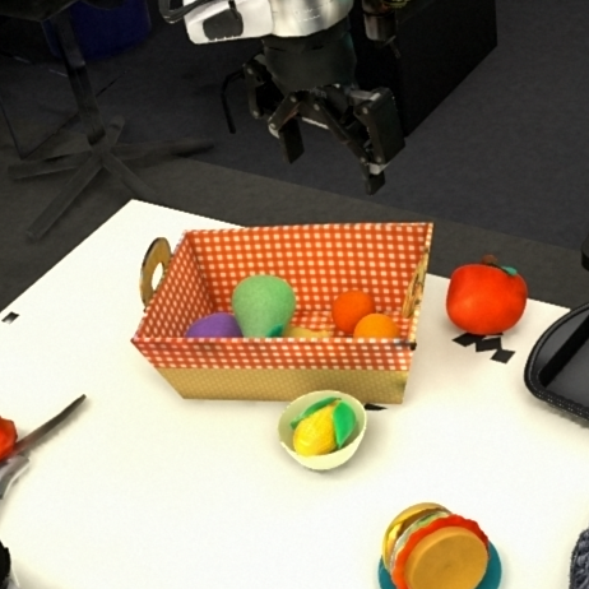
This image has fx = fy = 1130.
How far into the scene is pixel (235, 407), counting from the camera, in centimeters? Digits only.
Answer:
110.9
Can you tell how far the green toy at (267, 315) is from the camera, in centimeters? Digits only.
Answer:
109.1
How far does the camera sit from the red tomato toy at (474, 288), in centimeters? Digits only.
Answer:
108.8
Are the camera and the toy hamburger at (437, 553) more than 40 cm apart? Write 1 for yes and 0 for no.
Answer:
1
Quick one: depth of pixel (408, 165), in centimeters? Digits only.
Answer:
284.0
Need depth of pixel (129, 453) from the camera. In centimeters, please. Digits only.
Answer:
108.3
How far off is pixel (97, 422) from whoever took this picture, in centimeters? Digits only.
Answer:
112.4
